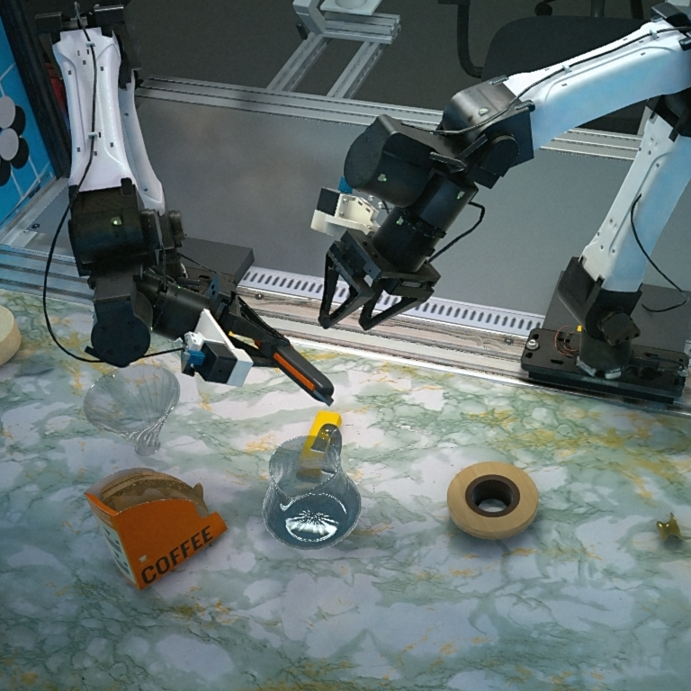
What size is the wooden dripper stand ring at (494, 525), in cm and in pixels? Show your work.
Physical span: about 9.9 cm
Opposite edges: (447, 500), (537, 500)
Span in pixels = 537 - 447 = 90 px
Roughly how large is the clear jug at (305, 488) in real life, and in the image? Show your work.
Physical span: about 12.2 cm
Opposite edges: (290, 439), (325, 547)
Span in pixels = sqrt((325 - 290)^2 + (547 - 439)^2) = 114 px
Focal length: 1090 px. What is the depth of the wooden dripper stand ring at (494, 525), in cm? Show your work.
Depth = focal length * physical span / span in pixels = 1090 * 9.9 / 90 = 119.9 cm
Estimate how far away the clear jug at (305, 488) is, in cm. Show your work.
Depth = focal length * physical span / span in pixels = 1090 * 12.2 / 114 = 116.6 cm
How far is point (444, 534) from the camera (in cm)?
119.6
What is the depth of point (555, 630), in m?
1.103
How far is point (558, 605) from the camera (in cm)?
112.4
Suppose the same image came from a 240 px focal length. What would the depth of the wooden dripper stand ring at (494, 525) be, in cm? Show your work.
Depth = focal length * physical span / span in pixels = 240 * 9.9 / 90 = 26.4 cm
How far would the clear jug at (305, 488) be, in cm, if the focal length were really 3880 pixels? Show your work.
Depth = focal length * physical span / span in pixels = 3880 * 12.2 / 114 = 415.2 cm
